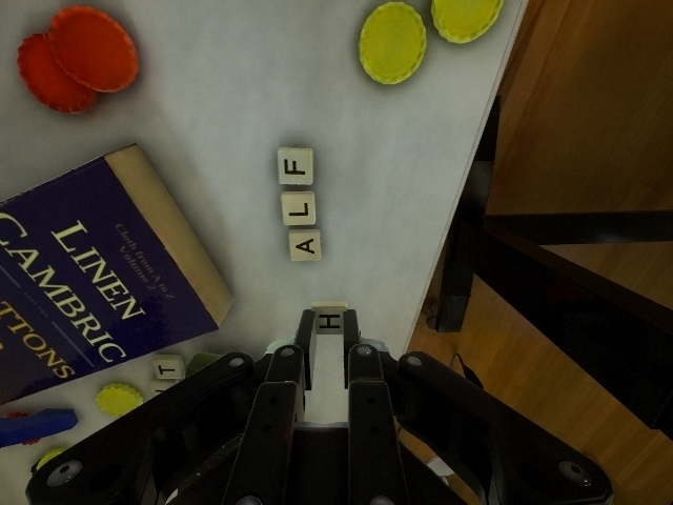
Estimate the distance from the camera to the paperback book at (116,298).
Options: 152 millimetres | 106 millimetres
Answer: 152 millimetres
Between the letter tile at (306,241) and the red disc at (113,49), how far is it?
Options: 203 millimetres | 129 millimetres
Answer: 129 millimetres
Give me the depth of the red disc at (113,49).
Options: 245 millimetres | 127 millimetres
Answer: 127 millimetres
